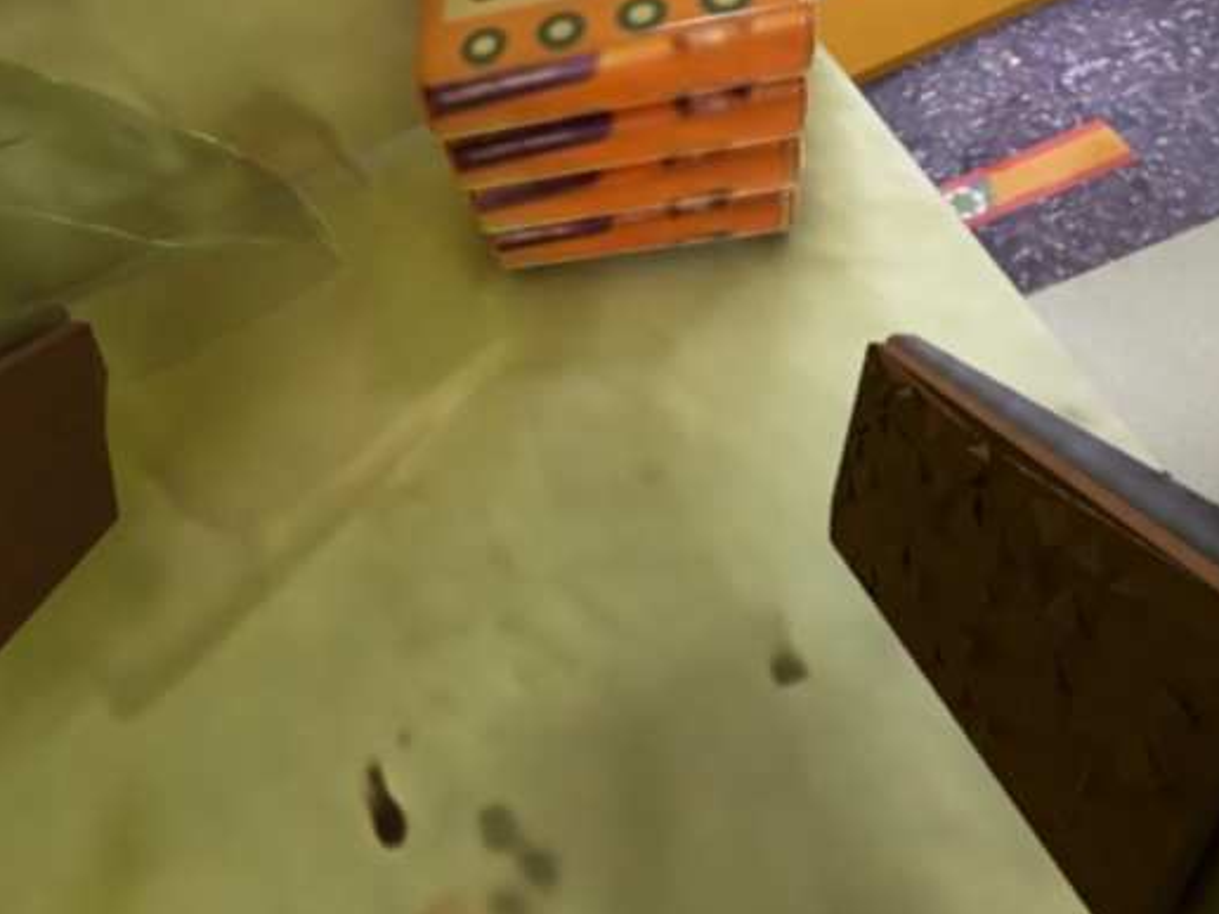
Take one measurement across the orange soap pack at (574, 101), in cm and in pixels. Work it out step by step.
True span ≈ 6.8 cm
Endpoints: (434, 134), (817, 45)
Span in pixels = √((817 - 434)² + (134 - 45)²) = 393 px
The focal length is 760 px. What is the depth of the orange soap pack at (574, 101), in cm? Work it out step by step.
Depth = focal length × true span / span in pixels = 760 × 6.8 / 393 = 13.2 cm
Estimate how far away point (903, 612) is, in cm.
7.4
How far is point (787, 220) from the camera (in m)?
0.168
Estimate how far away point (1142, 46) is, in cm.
124.2
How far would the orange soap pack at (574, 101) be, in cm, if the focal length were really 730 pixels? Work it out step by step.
Depth = focal length × true span / span in pixels = 730 × 6.8 / 393 = 12.6 cm
